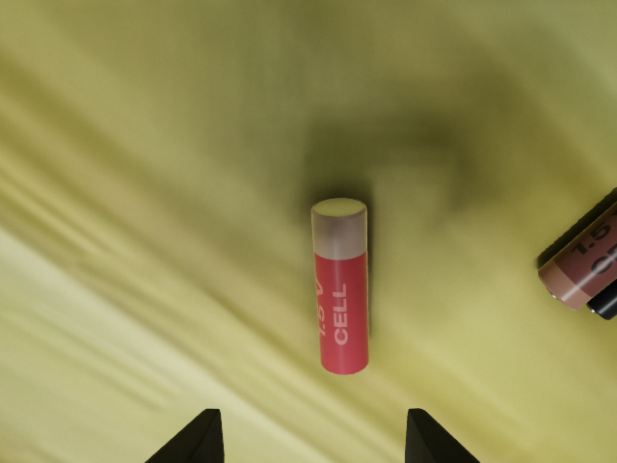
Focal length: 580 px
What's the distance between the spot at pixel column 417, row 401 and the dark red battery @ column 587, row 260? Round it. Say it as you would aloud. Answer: seven centimetres
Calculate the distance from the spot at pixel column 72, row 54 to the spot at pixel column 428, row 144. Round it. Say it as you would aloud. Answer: nine centimetres
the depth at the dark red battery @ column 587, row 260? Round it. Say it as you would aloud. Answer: fifteen centimetres
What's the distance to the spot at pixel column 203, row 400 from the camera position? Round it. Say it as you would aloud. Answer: nineteen centimetres
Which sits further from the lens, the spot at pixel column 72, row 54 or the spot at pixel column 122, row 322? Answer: the spot at pixel column 122, row 322
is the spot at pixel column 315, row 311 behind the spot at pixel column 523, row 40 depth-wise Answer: yes
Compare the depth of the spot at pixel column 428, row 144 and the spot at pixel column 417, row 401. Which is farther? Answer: the spot at pixel column 417, row 401
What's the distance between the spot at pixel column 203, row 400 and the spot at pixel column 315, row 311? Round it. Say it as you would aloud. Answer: five centimetres
